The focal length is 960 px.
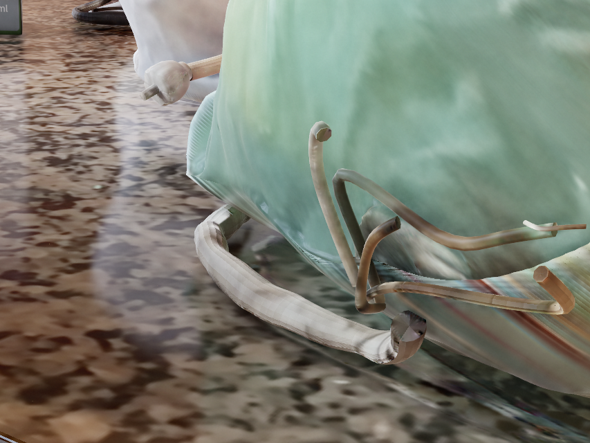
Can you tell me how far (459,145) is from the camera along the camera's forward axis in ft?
0.787

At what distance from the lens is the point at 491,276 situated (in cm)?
24.2

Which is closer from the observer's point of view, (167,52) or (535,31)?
(535,31)

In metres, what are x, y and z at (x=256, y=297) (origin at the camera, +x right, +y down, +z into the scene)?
(-0.013, 0.026, 0.324)

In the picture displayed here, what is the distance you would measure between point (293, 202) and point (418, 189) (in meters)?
0.064

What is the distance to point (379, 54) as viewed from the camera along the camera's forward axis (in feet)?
0.814

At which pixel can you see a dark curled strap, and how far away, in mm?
(111, 18), 918 mm

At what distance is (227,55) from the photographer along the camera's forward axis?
0.333 meters

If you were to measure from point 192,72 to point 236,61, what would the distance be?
23.8 centimetres

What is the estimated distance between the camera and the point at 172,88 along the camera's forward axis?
539 millimetres

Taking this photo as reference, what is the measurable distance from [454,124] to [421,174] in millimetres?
17

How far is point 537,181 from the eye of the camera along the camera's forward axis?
23.2cm

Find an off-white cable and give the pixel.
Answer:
(211, 241)

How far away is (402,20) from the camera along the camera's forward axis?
0.237 metres

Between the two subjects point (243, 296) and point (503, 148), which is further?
point (243, 296)

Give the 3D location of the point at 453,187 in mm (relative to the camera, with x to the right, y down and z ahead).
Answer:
(40, -9, 245)

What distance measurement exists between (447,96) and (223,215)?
171 millimetres

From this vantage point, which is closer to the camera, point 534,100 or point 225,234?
point 534,100

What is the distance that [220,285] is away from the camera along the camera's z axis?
1.128 ft
